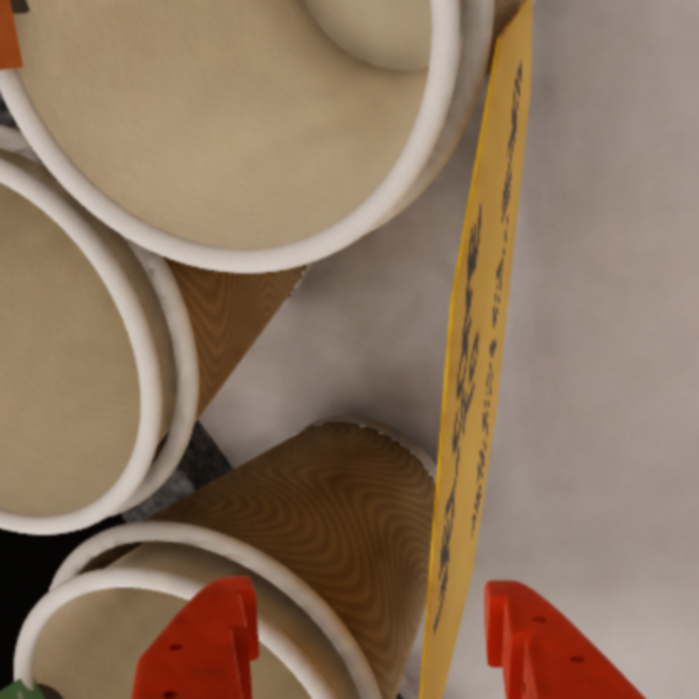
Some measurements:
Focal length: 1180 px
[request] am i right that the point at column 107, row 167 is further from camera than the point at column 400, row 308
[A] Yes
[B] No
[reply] B
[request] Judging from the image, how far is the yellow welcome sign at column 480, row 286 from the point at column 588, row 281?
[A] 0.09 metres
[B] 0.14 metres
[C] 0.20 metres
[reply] A
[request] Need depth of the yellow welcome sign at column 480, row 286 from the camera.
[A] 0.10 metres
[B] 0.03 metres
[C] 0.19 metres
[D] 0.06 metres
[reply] C
